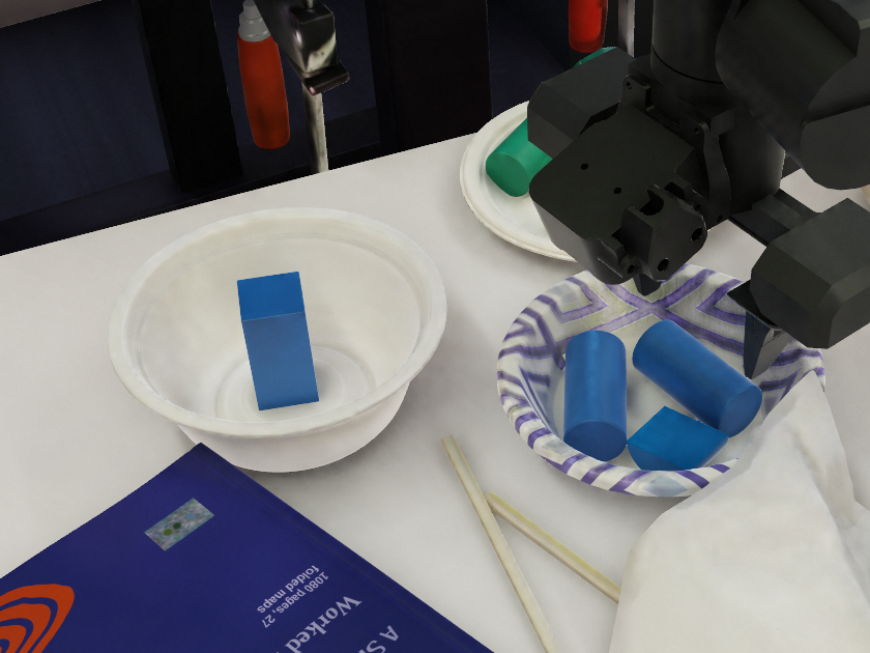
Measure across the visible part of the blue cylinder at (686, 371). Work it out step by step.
Physical span ≈ 6.6 cm
Edges: (641, 336), (751, 421)
Span in pixels = √((751 - 641)² + (421 - 336)²) = 139 px
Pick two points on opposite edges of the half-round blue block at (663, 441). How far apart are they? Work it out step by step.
Physical span ≈ 3.7 cm
Edges: (638, 430), (708, 462)
Span in pixels = √((708 - 638)² + (462 - 430)²) = 77 px
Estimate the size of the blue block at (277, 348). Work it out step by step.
Physical span ≈ 6.5 cm
Edges: (266, 275), (287, 406)
Span in pixels = √((287 - 266)² + (406 - 275)²) = 133 px
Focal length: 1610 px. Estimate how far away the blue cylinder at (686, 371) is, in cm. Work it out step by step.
Distance = focal length · physical span / span in pixels = 1610 · 6.6 / 139 = 76.4 cm
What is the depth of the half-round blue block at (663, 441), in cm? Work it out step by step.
Distance = focal length · physical span / span in pixels = 1610 · 3.7 / 77 = 77.4 cm
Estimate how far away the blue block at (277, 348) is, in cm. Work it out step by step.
Distance = focal length · physical span / span in pixels = 1610 · 6.5 / 133 = 78.7 cm
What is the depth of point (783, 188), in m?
0.893
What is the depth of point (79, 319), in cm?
83.3
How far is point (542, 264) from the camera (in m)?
0.853
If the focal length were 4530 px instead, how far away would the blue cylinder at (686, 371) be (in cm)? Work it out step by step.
Distance = focal length · physical span / span in pixels = 4530 · 6.6 / 139 = 215.1 cm
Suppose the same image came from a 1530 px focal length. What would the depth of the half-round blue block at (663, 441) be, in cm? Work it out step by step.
Distance = focal length · physical span / span in pixels = 1530 · 3.7 / 77 = 73.5 cm
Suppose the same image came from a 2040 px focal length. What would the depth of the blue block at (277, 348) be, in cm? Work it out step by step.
Distance = focal length · physical span / span in pixels = 2040 · 6.5 / 133 = 99.7 cm
